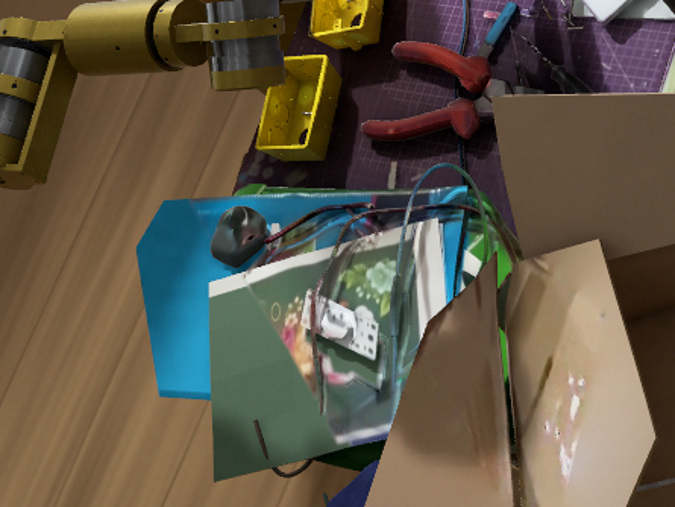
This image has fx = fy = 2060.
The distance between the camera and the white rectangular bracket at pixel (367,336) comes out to 191 centimeters.
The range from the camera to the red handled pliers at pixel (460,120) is 201 centimeters.
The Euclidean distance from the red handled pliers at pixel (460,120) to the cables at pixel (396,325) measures 23 centimeters.
